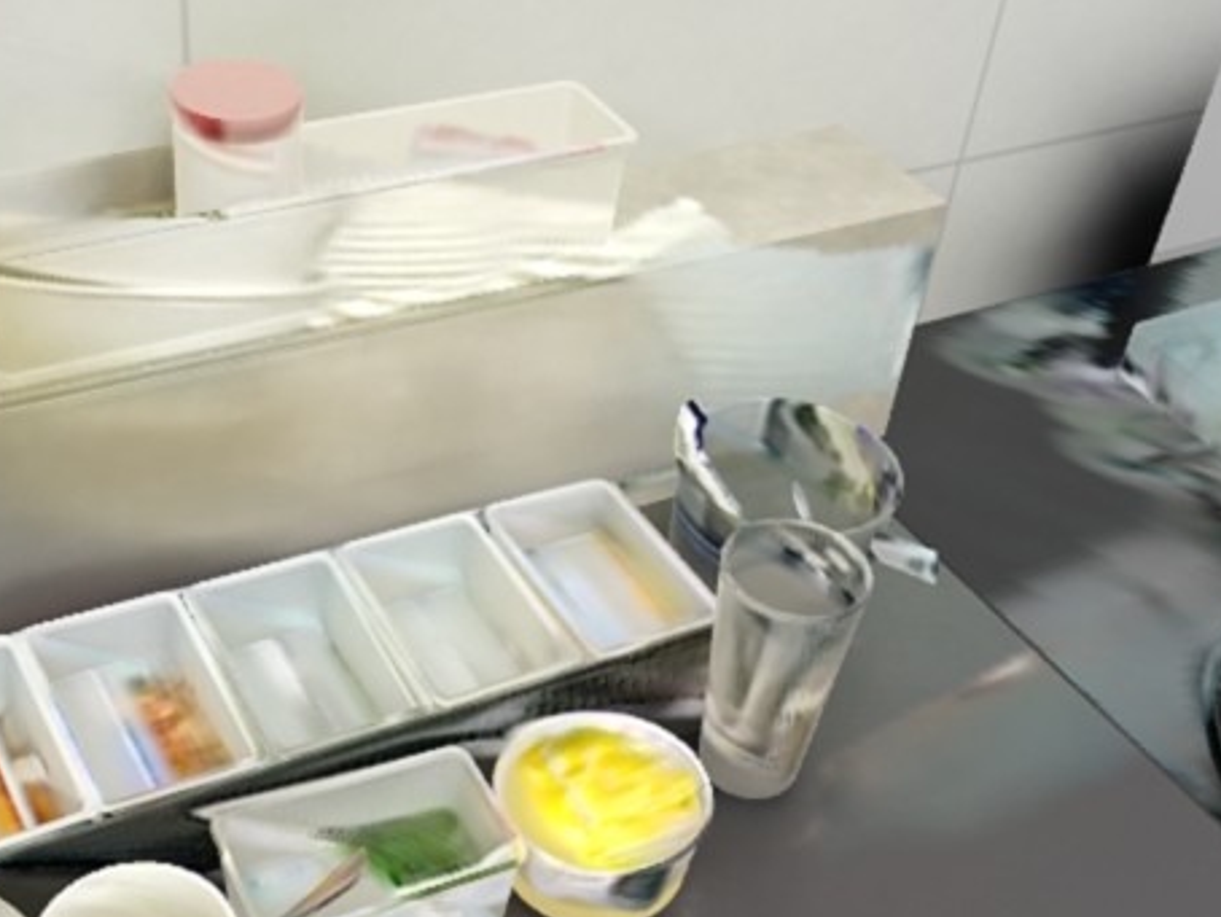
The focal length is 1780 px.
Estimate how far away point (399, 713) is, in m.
0.91
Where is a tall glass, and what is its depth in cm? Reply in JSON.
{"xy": [789, 617], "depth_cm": 90.2}
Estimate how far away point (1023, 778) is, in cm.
104.5
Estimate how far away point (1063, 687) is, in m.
1.11
